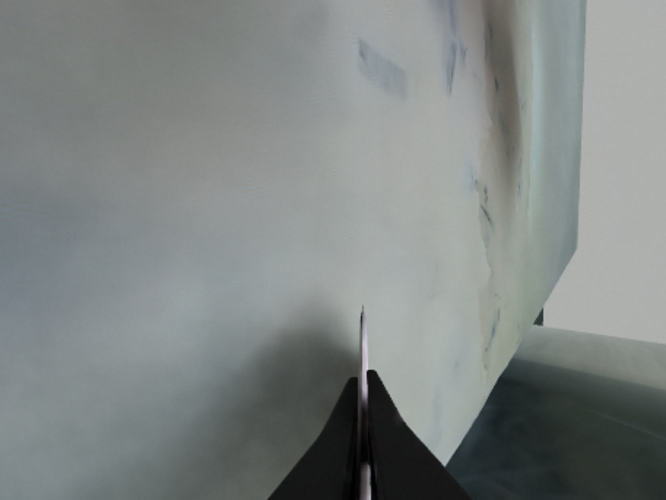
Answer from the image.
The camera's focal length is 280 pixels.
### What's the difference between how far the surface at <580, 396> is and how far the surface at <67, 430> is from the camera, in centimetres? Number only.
32

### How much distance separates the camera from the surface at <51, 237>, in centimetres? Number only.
8

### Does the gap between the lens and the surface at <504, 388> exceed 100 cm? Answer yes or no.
no

